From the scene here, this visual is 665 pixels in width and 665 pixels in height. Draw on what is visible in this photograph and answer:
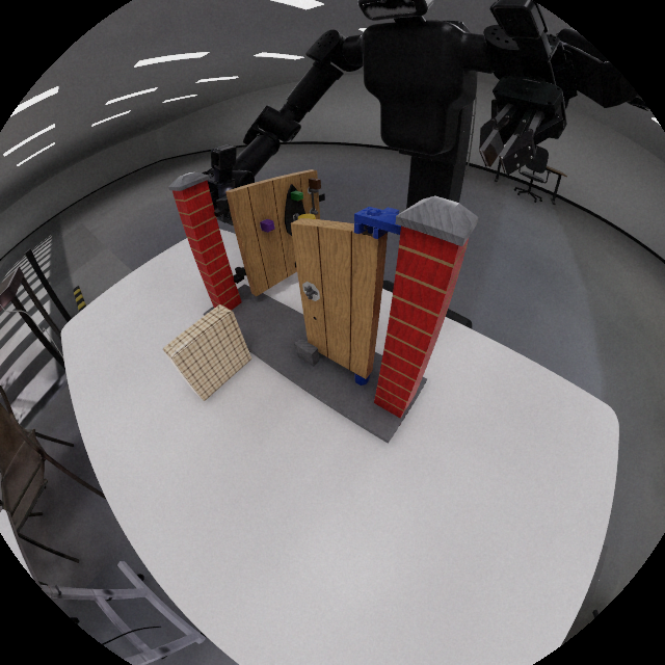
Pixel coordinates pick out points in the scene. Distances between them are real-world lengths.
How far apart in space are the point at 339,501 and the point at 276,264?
38.4 cm

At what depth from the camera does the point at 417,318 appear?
203 mm

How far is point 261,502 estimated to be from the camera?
0.256 meters

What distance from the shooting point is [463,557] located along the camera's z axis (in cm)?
19.5

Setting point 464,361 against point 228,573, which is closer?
point 228,573

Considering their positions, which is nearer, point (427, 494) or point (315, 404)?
point (427, 494)

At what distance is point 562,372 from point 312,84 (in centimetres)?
192.5

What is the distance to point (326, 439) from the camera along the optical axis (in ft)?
1.024

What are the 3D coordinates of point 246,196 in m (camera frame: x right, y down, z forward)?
(-0.125, -0.198, 0.343)

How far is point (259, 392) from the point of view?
1.184 feet

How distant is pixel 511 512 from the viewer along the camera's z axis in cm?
22.0

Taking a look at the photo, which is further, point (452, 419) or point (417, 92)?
point (417, 92)

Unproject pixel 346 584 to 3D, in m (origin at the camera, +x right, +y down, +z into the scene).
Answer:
(0.015, 0.261, 0.190)

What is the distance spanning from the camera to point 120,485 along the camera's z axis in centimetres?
24.7

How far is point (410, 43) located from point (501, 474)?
2.655ft

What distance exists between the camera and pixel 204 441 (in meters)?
0.308

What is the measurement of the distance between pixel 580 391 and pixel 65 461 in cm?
218.1
